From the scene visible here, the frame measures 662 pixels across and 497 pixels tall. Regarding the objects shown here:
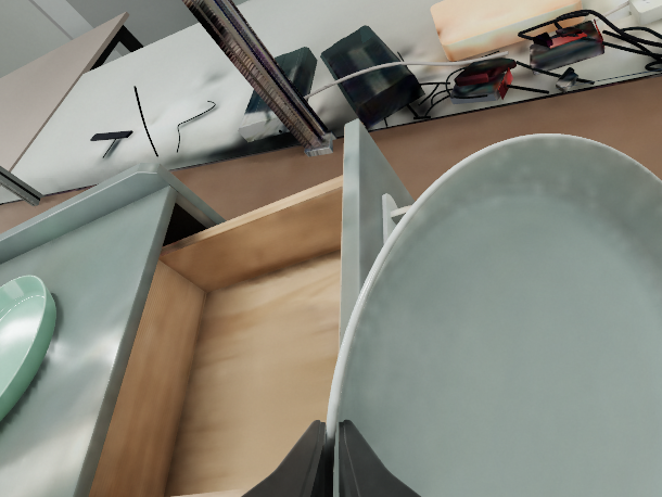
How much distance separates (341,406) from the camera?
13.2cm

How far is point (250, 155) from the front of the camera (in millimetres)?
1145

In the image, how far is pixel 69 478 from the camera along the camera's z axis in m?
0.367

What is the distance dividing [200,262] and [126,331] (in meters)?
0.176

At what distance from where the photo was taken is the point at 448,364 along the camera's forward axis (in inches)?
5.89

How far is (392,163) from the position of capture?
878 millimetres

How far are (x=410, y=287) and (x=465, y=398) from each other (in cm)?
3.7

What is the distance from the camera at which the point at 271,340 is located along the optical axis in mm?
549

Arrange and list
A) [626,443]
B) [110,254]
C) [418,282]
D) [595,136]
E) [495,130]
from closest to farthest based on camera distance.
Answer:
[418,282] → [626,443] → [110,254] → [595,136] → [495,130]

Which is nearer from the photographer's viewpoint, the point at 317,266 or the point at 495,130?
the point at 317,266

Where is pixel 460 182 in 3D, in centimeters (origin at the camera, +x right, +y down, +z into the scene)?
(3.7, -1.9, 14.6)

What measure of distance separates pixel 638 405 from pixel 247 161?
1.009 meters

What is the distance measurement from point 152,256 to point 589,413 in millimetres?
407

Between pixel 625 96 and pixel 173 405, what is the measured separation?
0.699 metres

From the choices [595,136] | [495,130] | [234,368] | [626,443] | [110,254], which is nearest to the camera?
[626,443]

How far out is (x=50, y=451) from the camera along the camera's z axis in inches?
15.55

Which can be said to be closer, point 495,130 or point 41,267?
point 41,267

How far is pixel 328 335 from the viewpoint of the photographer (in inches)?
20.15

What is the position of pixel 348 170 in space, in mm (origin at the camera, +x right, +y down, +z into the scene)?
(15, -64, 421)

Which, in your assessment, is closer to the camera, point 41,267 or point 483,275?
point 483,275

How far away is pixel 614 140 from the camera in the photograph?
0.670 metres

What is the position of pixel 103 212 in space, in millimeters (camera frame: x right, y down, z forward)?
(-256, -41, 575)

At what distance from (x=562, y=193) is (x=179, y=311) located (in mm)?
506
